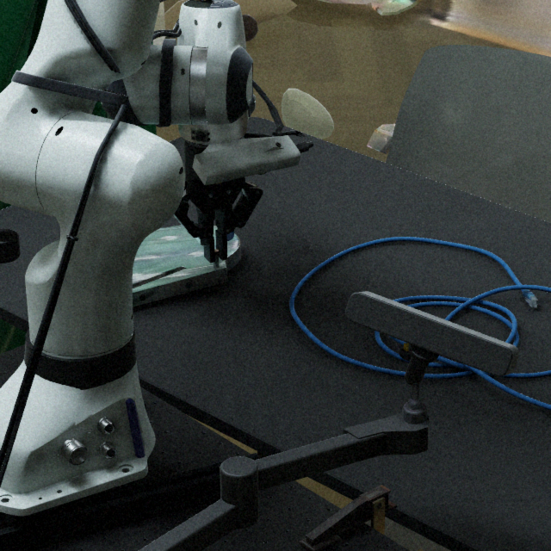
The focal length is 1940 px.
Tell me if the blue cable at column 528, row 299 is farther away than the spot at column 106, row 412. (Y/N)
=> Y
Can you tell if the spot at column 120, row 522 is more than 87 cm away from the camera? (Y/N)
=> Y
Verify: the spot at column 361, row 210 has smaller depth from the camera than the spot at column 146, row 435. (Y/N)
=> N
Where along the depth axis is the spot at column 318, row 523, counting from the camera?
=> Approx. 207 cm
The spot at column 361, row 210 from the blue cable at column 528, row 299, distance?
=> Approx. 36 cm
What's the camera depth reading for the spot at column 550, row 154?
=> Approx. 312 cm
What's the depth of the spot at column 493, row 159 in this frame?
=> Approx. 317 cm
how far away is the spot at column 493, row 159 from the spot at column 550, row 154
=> Approx. 10 cm
